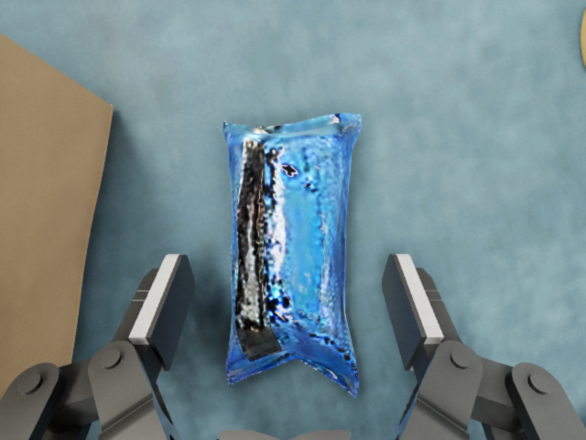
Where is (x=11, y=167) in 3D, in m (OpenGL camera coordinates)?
(-0.093, 0.017, -0.100)

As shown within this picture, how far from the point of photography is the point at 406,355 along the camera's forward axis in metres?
0.104

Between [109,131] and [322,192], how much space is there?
10.9 cm

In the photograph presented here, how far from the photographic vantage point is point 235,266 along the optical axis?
0.126 meters

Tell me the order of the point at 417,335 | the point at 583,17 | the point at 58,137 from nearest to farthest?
the point at 417,335
the point at 58,137
the point at 583,17

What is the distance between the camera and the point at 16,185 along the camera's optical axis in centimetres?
10.3

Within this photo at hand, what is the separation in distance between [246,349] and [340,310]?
0.138 feet

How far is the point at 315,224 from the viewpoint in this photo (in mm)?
114

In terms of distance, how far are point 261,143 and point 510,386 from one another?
0.107m

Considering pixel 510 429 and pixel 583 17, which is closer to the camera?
pixel 510 429

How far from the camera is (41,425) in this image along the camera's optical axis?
0.074 metres

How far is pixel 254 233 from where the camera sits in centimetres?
11.3

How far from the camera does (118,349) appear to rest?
0.087 m

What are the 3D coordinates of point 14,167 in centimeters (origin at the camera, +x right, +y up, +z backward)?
(-9.3, 1.8, -10.1)

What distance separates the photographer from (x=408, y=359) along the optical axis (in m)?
0.101

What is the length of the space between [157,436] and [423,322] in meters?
0.078

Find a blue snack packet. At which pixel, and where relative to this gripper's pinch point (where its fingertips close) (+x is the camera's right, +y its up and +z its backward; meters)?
(270, 290), offset (-0.006, -0.009, 0.015)
